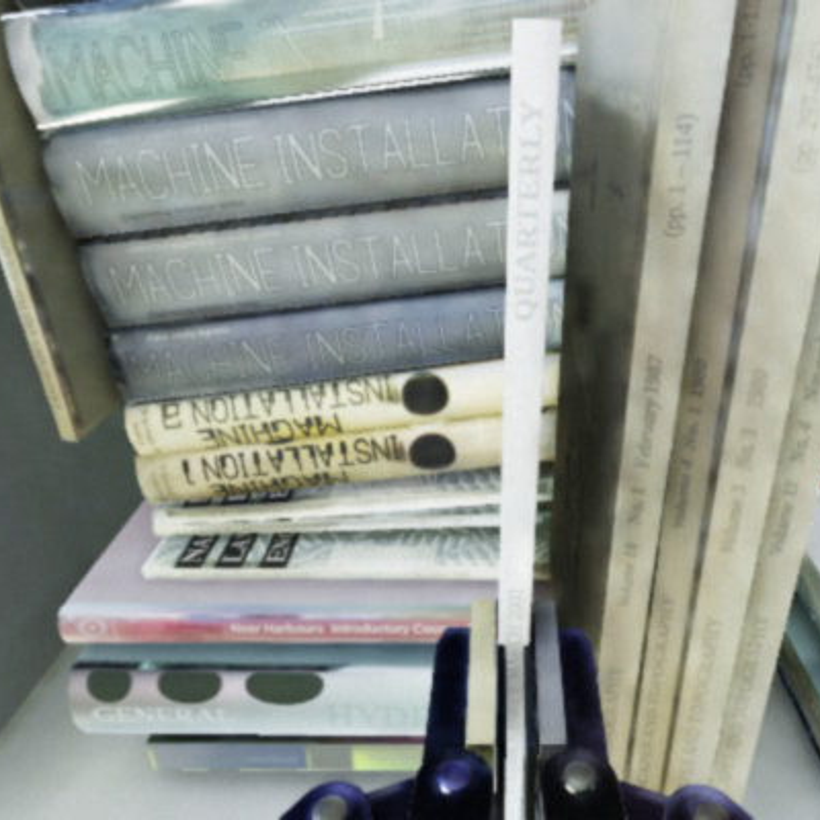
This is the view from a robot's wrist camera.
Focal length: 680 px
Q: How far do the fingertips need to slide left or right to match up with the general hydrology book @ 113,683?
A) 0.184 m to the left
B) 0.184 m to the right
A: A
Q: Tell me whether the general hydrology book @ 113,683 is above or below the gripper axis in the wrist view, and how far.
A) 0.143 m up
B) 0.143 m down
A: B
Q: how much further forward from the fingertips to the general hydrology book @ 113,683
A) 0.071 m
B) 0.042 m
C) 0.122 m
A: C
